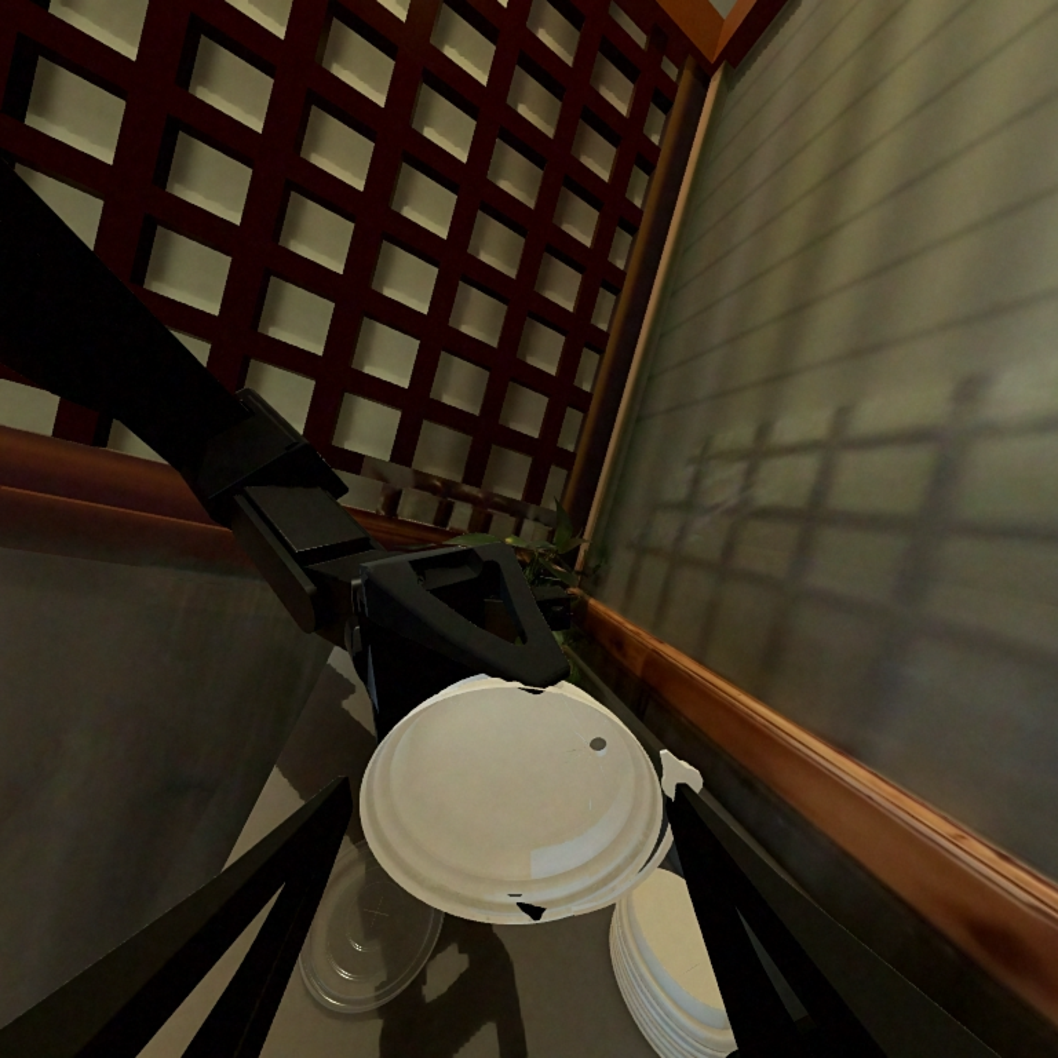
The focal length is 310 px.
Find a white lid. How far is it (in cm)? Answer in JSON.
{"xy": [451, 795], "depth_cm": 11.5}
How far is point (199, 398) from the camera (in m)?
0.311
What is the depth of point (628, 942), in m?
0.221
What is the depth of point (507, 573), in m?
0.134
